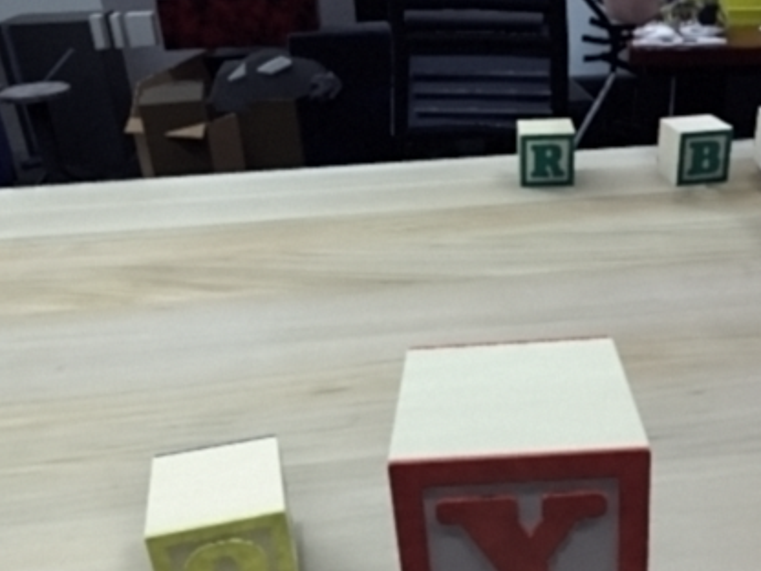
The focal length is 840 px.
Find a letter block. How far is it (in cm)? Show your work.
Pixel: (696, 138)
Endpoints: (658, 150), (731, 150)
Span in pixels = 731 - 658 = 73 px
Actual span ≈ 3.9 cm
Depth = focal length × actual span / span in pixels = 840 × 3.9 / 73 = 44.9 cm
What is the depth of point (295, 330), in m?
0.32
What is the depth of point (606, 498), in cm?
9.5
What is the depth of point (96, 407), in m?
0.28
